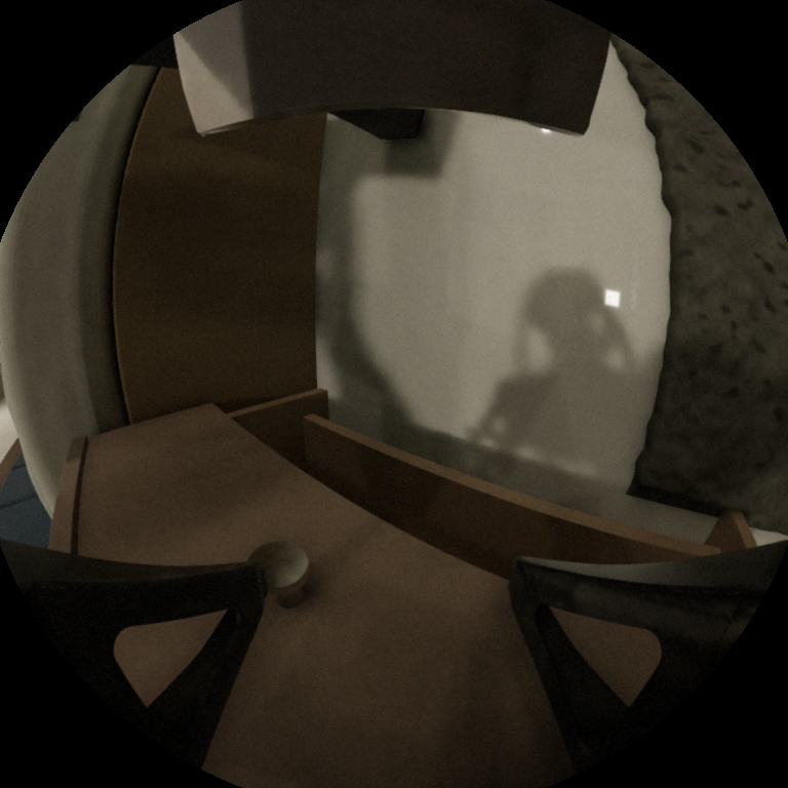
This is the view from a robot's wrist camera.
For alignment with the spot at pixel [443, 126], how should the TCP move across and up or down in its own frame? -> Right 5.5 cm / up 34.8 cm
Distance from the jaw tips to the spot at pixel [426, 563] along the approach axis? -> 4.0 cm
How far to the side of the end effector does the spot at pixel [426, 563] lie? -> Right 1.6 cm
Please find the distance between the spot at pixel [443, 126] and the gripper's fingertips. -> 37.3 cm
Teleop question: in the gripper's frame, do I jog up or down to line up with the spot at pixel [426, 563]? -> Down
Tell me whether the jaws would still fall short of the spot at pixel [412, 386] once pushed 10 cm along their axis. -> Yes
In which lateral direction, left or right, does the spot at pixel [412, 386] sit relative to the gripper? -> Right
